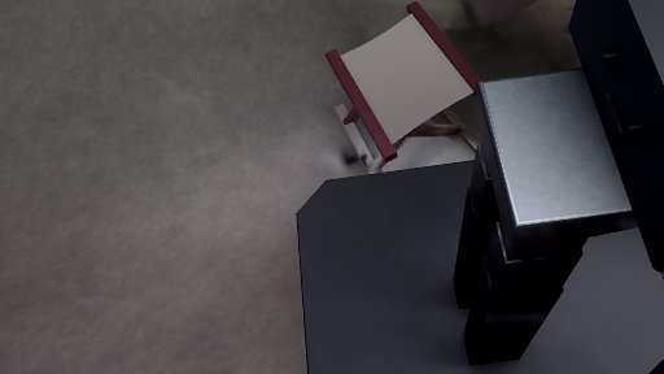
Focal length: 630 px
> Depth reading at the stool @ [389, 77], in meters?
1.319
> Guess how far pixel [630, 113] is from the lens. Use meters.
0.501
> Which is at less depth: pixel [625, 143] or pixel [625, 314]?
pixel [625, 143]
